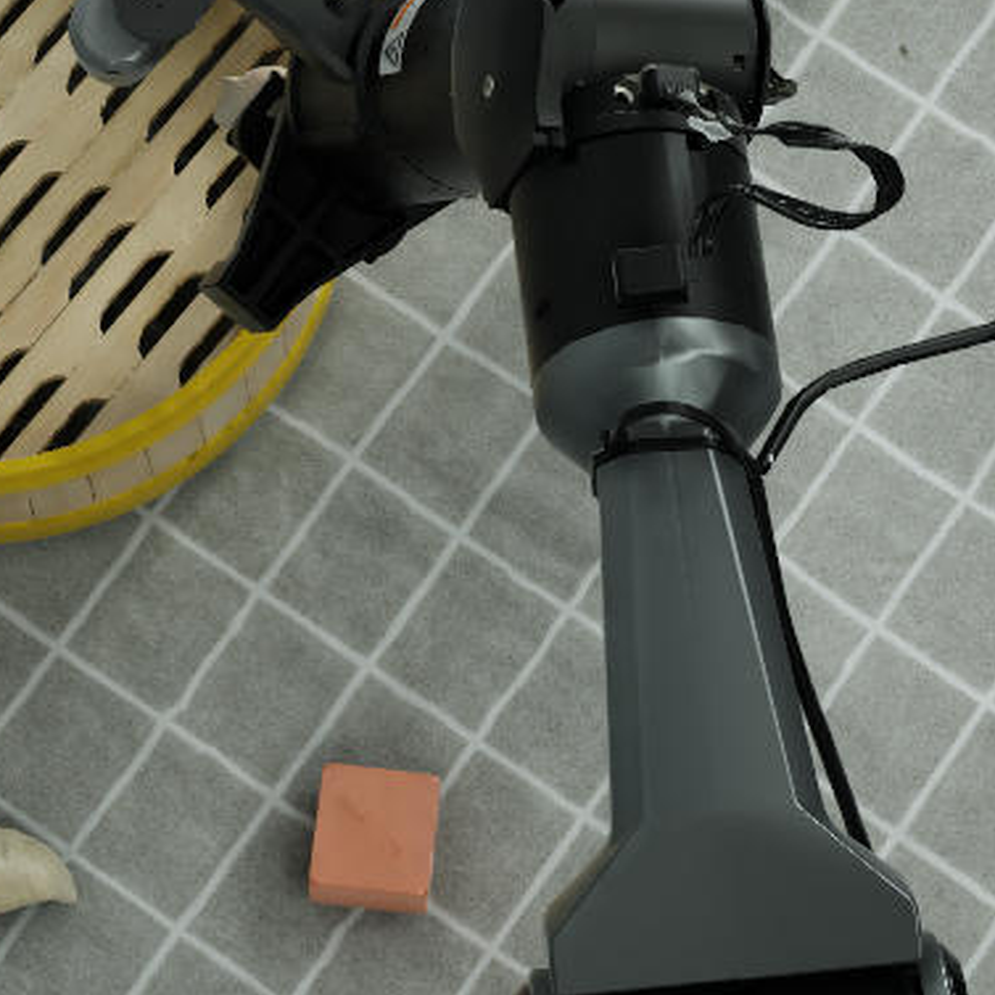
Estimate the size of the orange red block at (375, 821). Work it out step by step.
Actual span ≈ 4.2 cm
Edges: (366, 907), (382, 768)
Apparent span = √((382 − 366)² + (907 − 768)²) = 140 px
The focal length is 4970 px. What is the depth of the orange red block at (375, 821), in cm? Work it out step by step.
Distance = focal length × actual span ÷ apparent span = 4970 × 4.2 ÷ 140 = 149.1 cm
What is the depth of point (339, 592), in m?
1.46
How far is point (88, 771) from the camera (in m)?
1.45
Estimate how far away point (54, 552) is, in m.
1.47
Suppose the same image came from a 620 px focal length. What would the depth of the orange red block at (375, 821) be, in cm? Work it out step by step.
Distance = focal length × actual span ÷ apparent span = 620 × 4.2 ÷ 140 = 18.6 cm
